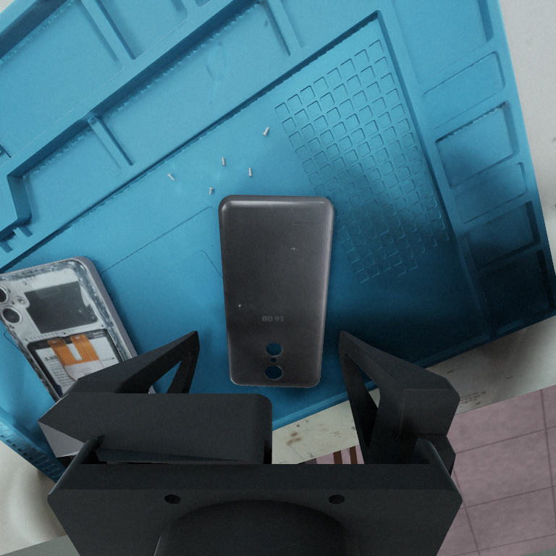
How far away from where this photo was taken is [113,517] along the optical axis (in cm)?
6.8

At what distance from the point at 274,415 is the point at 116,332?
140 mm

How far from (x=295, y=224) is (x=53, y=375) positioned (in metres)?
0.214

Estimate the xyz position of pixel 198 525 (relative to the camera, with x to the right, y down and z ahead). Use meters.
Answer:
(-0.019, 0.059, 0.063)

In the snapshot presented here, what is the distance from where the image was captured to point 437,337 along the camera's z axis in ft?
0.644

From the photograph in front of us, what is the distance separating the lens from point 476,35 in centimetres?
13.4

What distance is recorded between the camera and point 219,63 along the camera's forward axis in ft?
0.455

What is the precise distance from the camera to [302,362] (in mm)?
198

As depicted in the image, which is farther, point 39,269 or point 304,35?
point 39,269

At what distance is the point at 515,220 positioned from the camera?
0.166m

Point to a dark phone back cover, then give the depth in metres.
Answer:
(297, 238), 0.165 metres

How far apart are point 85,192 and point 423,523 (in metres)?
0.215

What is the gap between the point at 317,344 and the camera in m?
0.193

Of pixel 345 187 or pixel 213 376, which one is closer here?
pixel 345 187

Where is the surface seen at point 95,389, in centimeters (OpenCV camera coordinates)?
(-6.1, 3.7, 8.9)

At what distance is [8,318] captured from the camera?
0.182 meters

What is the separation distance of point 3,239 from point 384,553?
0.252 m

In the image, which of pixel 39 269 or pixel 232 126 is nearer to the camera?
pixel 232 126
